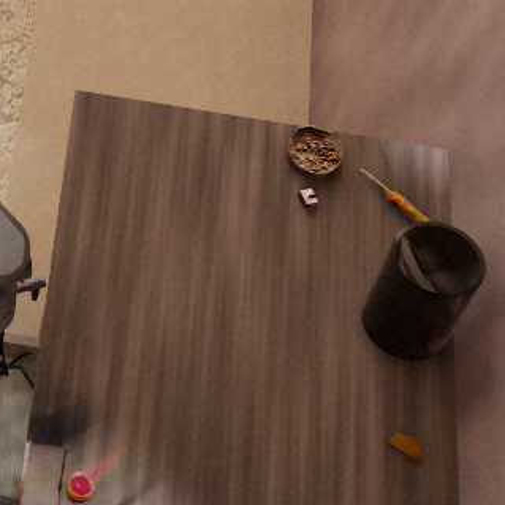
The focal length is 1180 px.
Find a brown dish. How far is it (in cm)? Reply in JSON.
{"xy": [317, 146], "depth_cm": 159.4}
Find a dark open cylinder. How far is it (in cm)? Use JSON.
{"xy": [426, 311], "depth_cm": 138.2}
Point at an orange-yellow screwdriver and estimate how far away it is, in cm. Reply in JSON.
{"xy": [417, 217], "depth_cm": 156.8}
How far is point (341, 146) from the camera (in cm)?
159.2
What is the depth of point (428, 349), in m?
1.466
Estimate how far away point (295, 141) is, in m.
1.594
